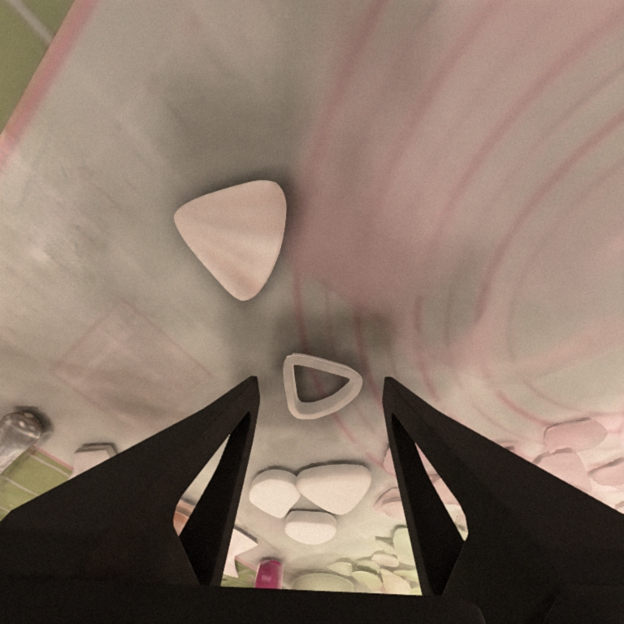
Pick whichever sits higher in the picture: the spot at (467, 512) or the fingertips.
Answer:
The fingertips
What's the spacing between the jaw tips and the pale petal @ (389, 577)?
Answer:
193 mm
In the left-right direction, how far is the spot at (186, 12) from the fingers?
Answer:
Left: 40 mm
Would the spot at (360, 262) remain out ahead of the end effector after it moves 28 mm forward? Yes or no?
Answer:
No
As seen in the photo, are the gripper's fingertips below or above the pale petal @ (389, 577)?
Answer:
Above
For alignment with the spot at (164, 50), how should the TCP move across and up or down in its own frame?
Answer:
Left: 49 mm and up: 116 mm
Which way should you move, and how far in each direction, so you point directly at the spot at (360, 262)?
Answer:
Right: 15 mm and up: 52 mm
